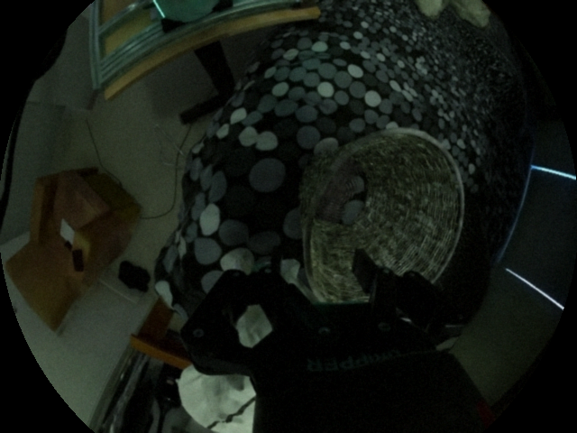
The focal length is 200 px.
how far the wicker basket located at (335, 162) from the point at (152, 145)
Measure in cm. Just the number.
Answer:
132.5
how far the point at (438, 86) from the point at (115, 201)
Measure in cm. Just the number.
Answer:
164.1
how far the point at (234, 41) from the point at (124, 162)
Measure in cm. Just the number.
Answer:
110.4
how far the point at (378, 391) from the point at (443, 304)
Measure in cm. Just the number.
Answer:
8.5
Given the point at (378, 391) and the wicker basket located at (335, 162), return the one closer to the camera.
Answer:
point at (378, 391)
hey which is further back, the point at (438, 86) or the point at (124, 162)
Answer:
point at (124, 162)
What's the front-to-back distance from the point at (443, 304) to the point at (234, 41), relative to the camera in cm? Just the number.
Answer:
83.1
